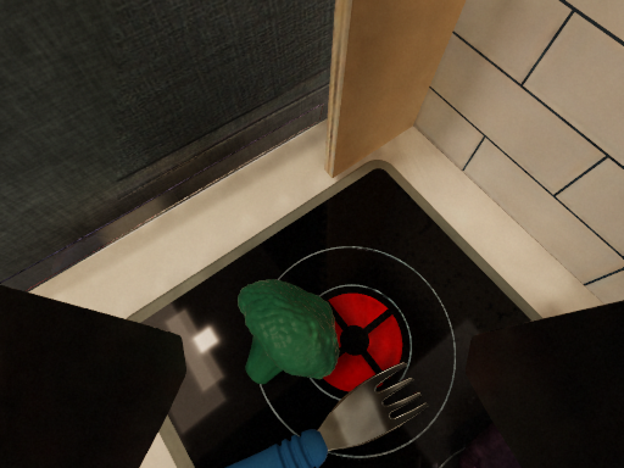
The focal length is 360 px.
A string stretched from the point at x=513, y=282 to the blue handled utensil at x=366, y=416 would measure 0.116 m.
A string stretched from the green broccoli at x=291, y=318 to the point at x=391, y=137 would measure 0.153 m.
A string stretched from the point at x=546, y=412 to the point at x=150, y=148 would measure 0.298 m.
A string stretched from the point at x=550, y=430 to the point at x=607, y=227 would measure 0.163 m.
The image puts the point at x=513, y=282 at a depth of 0.210 m.
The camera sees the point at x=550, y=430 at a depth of 0.061 m.
